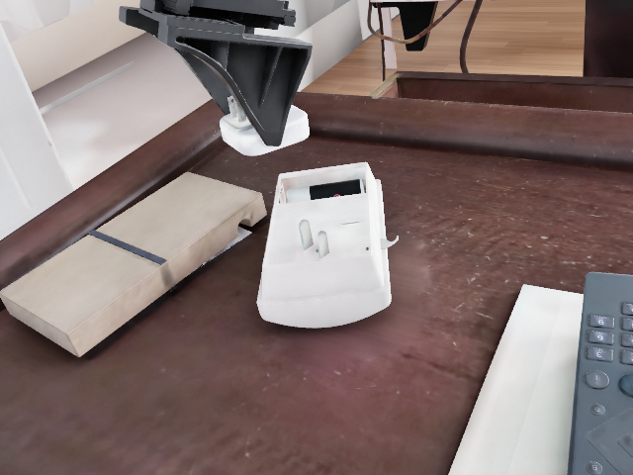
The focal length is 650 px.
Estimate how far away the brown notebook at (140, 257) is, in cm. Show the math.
Actual size ≈ 16.4 cm
Opposite edges: (32, 328), (246, 189)
Size in the image = √((246 − 32)² + (328 − 189)²) = 255 px
Depth = focal length × actual size ÷ size in the image = 650 × 16.4 ÷ 255 = 41.8 cm
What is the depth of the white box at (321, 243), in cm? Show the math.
Actual size ≈ 6.8 cm
Opposite edges: (267, 237), (386, 251)
Size in the image = √((386 − 267)² + (251 − 237)²) = 120 px
Depth = focal length × actual size ÷ size in the image = 650 × 6.8 ÷ 120 = 36.8 cm
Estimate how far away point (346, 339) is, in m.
0.350
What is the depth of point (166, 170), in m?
0.535
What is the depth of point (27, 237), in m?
0.458
